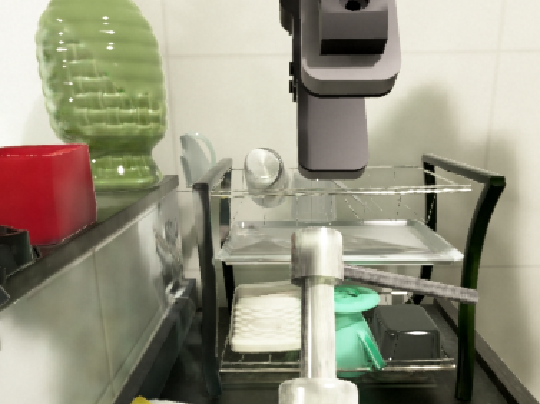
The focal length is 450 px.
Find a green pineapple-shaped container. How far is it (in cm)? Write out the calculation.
Pixel: (95, 59)
Opposite edges: (41, 92), (164, 77)
Span in pixels = √((164 − 41)² + (92 − 77)²) = 124 px
True span ≈ 19.0 cm
Depth = focal length × true span ÷ span in pixels = 450 × 19.0 ÷ 124 = 69.0 cm
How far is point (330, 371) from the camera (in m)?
0.097
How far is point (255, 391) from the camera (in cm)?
70.2
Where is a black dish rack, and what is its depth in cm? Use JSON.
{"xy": [202, 196], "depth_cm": 58.8}
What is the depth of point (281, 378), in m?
0.735
